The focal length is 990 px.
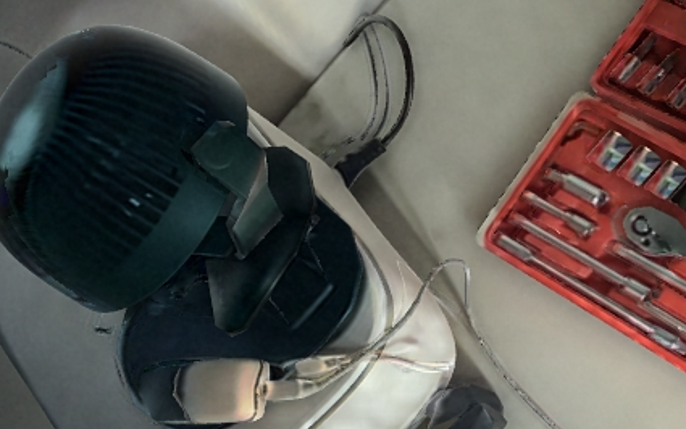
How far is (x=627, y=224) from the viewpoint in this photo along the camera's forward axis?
2.269 ft

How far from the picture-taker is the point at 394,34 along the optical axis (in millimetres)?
789

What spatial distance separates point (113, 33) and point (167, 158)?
73 mm

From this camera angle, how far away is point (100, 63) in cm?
44.8

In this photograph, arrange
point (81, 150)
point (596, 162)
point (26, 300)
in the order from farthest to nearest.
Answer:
point (596, 162) > point (26, 300) > point (81, 150)

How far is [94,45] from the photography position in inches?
18.03

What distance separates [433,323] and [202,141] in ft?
0.924

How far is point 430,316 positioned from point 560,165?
0.152m

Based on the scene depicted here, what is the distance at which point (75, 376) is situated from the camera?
63.1 cm

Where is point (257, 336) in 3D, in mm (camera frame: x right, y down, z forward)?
(-51, 72, 578)

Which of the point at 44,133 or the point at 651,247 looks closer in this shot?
the point at 44,133

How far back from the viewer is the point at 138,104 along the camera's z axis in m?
0.441

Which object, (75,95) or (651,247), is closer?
(75,95)

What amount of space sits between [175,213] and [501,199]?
33.4 cm

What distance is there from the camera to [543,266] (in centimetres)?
71.0

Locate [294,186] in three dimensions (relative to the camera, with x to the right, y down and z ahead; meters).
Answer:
(-0.027, -0.015, 0.549)

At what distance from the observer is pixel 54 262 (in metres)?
0.455
